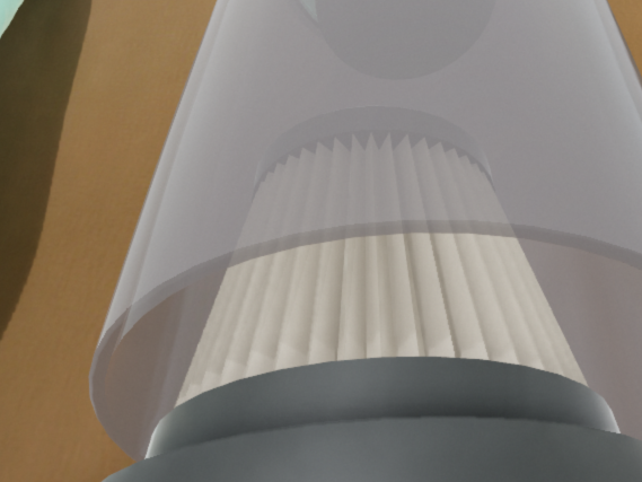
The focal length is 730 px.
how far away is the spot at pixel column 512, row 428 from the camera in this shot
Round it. approx. 6 centimetres
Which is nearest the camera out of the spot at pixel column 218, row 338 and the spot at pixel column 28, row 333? the spot at pixel column 218, row 338
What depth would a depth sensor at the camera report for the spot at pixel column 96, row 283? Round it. approx. 17 centimetres
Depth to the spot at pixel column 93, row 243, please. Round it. approx. 18 centimetres
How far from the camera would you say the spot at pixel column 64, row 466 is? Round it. approx. 14 centimetres
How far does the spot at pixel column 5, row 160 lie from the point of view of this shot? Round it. approx. 20 centimetres
